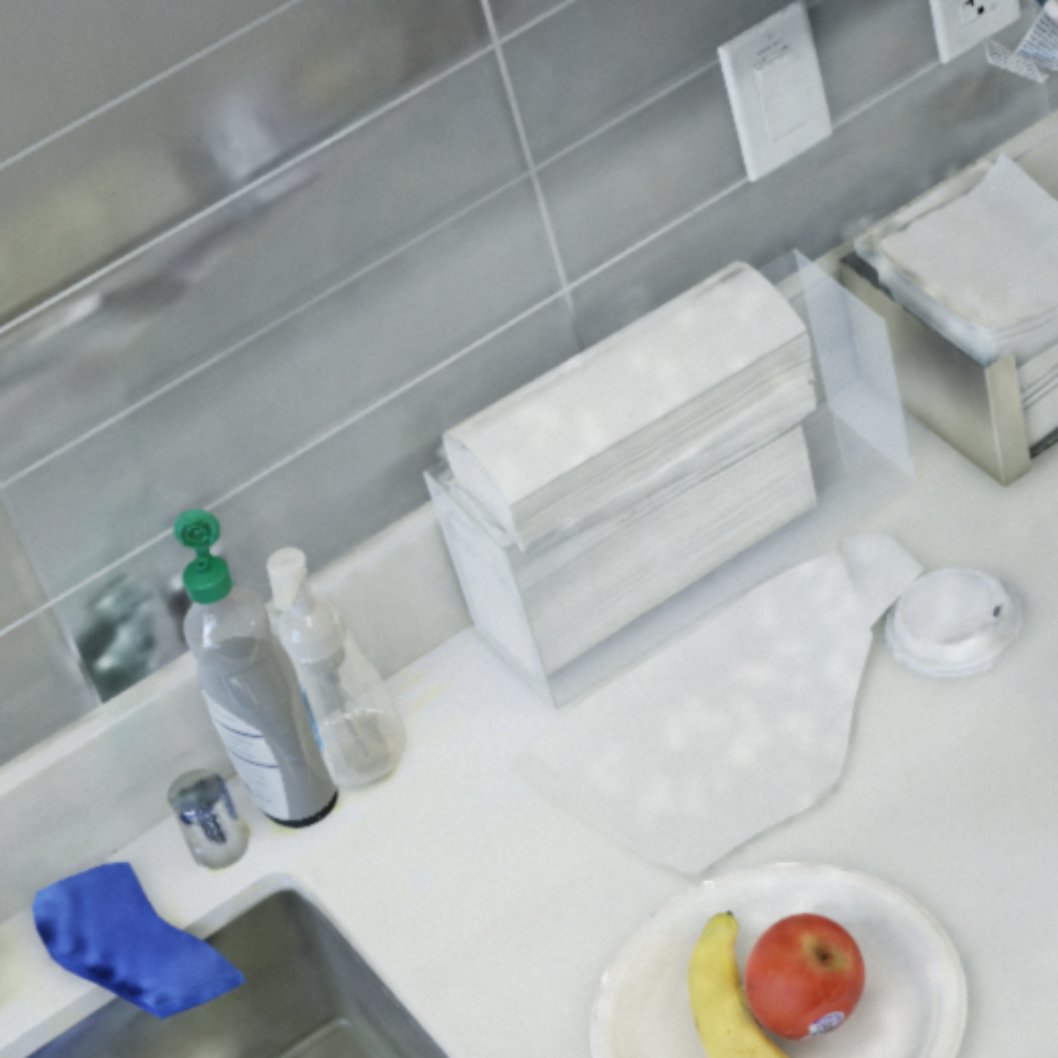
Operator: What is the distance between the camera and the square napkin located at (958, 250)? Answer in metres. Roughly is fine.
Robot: 2.4
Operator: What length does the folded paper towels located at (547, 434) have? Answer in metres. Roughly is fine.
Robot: 0.2
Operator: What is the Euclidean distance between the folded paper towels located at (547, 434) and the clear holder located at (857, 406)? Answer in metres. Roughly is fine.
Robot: 0.2
